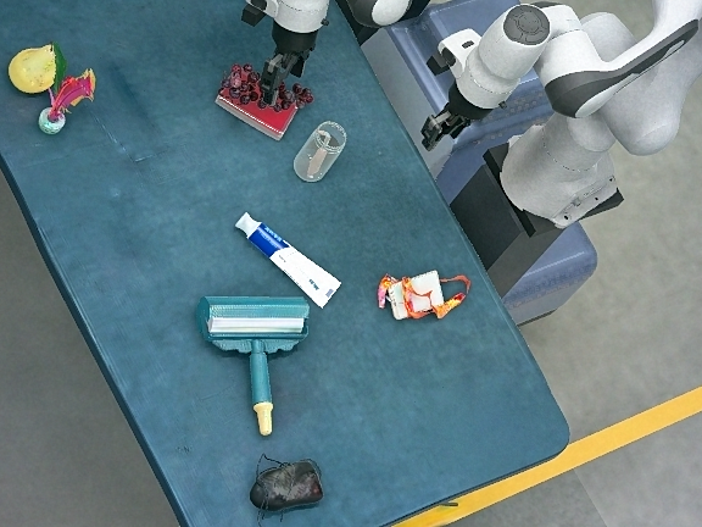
Operator: Find the real distance, not the image one, between the teal lint roller located at [258, 329] and the clear jar located at [319, 157]. Round it. Answer in a sentence.
Robot: Taking depth into account, the teal lint roller located at [258, 329] and the clear jar located at [319, 157] are 0.3 metres apart.
Operator: Measure the straight-line distance from the dark red grapes located at [250, 84] to the orange lanyard located at [407, 290]. Round it. Reply in plain English.
Robot: Straight-line distance, the dark red grapes located at [250, 84] to the orange lanyard located at [407, 290]: 0.4 metres.
Operator: Distance of the black computer mouse located at [290, 491] relative to the spot at [65, 229]? Round it. Answer in a sentence.
Robot: The straight-line distance between the spot at [65, 229] and the black computer mouse located at [290, 491] is 0.6 metres.
